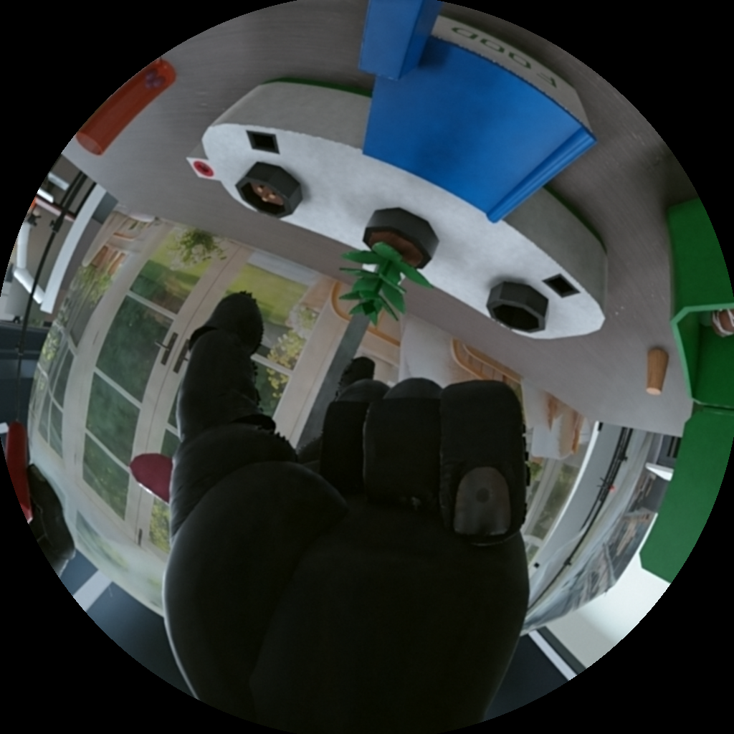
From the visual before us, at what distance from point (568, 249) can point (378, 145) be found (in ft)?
0.40

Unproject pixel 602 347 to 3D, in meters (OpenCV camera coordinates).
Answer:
(0.320, -0.027, 0.245)

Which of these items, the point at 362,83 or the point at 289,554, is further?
the point at 362,83

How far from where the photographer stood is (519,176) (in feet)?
0.23

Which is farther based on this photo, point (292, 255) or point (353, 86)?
point (292, 255)

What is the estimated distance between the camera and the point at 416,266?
164 mm

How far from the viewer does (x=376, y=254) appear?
0.486 ft

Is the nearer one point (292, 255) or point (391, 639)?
point (391, 639)

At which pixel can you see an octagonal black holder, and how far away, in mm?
(289,186), 132 mm

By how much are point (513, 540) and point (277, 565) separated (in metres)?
0.05

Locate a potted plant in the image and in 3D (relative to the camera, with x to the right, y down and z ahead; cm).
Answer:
[403,240], at (2.1, -7.4, 13.7)

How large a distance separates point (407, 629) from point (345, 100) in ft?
0.67

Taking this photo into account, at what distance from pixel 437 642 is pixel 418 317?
0.54 meters

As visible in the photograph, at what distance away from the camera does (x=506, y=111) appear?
0.04m

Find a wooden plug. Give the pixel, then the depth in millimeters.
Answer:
(656,372), 158 millimeters

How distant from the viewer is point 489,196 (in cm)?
8.8

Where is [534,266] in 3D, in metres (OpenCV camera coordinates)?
(0.099, -0.060, 0.122)

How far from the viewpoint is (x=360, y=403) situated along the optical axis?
0.06 metres

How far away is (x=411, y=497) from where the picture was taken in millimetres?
47

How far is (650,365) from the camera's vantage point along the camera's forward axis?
0.17m
